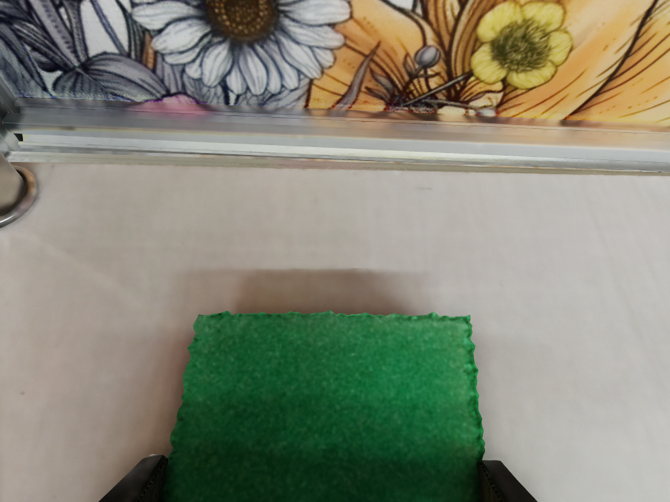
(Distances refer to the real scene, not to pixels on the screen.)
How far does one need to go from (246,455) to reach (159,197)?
0.108 meters

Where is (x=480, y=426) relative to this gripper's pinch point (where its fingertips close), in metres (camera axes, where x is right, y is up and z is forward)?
(0.034, 0.011, 0.001)

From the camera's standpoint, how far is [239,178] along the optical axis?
0.570 ft

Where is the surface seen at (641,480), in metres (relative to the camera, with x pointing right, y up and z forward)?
(0.079, -0.059, 0.116)

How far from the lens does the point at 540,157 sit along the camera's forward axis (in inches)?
12.65

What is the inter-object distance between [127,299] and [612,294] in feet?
0.516

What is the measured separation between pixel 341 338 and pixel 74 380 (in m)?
0.081

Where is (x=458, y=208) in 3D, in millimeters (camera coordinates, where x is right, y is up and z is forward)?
(46, 16, 166)

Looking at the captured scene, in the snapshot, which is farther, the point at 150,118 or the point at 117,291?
the point at 150,118

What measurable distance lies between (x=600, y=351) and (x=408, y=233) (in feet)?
0.229

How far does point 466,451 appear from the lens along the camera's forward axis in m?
0.095

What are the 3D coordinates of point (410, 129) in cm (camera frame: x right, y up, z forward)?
(5.4, 8.7, 32.0)

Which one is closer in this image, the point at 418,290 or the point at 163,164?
the point at 418,290

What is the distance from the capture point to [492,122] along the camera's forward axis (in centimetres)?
31.4

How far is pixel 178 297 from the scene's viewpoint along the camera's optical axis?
5.70 inches

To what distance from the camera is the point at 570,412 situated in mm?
125

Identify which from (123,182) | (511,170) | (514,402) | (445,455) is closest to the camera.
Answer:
(445,455)

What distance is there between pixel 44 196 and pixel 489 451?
0.174 meters

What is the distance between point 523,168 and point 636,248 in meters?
0.122

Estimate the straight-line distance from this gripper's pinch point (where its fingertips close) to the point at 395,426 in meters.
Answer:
0.019

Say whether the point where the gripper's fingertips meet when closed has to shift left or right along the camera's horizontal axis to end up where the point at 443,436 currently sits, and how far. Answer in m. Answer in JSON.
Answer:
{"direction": "right", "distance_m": 0.026}

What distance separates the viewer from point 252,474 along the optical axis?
0.092 metres

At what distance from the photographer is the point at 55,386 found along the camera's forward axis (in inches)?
5.05

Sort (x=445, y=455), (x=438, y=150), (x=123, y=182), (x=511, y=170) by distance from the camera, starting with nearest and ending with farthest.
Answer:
(x=445, y=455)
(x=123, y=182)
(x=511, y=170)
(x=438, y=150)

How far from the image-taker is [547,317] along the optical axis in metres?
0.142
